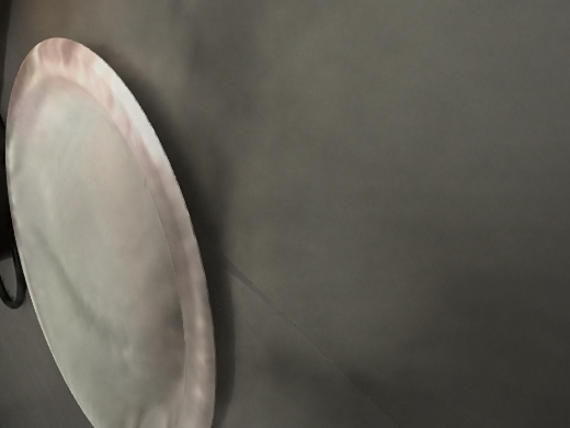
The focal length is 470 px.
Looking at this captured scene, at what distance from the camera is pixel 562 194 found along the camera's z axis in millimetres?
103

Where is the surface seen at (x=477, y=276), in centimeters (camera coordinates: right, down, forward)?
(4.8, 1.5, 12.0)

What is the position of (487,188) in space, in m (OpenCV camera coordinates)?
(0.048, -0.006, 0.114)

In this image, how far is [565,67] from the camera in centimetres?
9.8

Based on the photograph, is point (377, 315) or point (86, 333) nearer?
point (377, 315)

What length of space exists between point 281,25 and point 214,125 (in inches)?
1.91

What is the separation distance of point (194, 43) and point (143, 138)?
41 millimetres

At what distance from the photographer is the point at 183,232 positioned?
16.9 cm

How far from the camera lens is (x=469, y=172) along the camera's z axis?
11.6 cm

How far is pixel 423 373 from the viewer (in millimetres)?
138

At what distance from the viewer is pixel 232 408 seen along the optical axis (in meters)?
0.211

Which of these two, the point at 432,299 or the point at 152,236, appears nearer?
the point at 432,299

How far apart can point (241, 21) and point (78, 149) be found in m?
0.149

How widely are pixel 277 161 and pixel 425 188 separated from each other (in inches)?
2.09

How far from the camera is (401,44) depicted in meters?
0.120

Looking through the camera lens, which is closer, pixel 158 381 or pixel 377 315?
pixel 377 315

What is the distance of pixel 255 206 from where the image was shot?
171mm

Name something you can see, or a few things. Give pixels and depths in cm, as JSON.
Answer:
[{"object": "white plate", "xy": [132, 248], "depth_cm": 23.9}]
